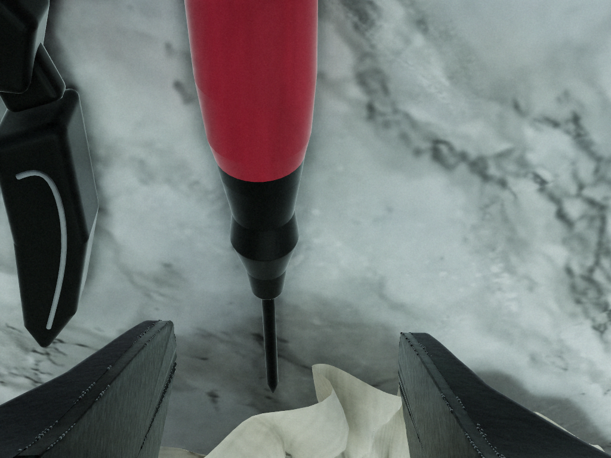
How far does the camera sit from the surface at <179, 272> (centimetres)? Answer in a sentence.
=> The estimated depth of the surface at <179, 272> from the camera is 21.4 cm.
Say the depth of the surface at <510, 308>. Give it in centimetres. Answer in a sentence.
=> From where the picture was taken, the surface at <510, 308> is about 22.4 cm away.
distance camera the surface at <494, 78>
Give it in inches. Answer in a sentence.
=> The z-distance from the camera to the surface at <494, 78> is 6.4 in.
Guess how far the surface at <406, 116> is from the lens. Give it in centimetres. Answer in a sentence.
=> Along the camera's viewing axis, the surface at <406, 116> is 17.0 cm out.
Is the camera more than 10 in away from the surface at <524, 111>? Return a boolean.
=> False
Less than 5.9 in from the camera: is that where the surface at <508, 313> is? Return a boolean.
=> False
